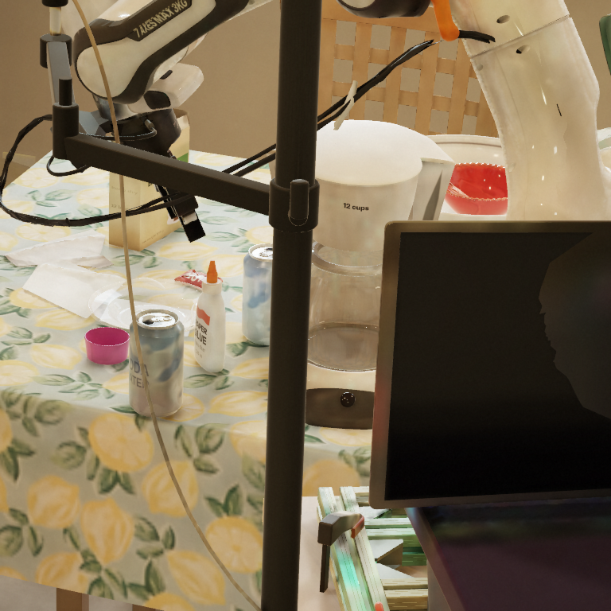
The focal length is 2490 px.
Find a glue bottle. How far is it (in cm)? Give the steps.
Location: (206, 315)
Endpoints: (210, 294), (210, 372)
Size in the image = 372 - 294 = 78 px
Real size: about 10.2 cm
Distance = focal length * real size / size in the image = 2490 * 10.2 / 78 = 325.6 cm
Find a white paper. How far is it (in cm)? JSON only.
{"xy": [55, 250], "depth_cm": 349.8}
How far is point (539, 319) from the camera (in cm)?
218.7
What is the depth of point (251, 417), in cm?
306.3
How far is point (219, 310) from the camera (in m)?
3.142
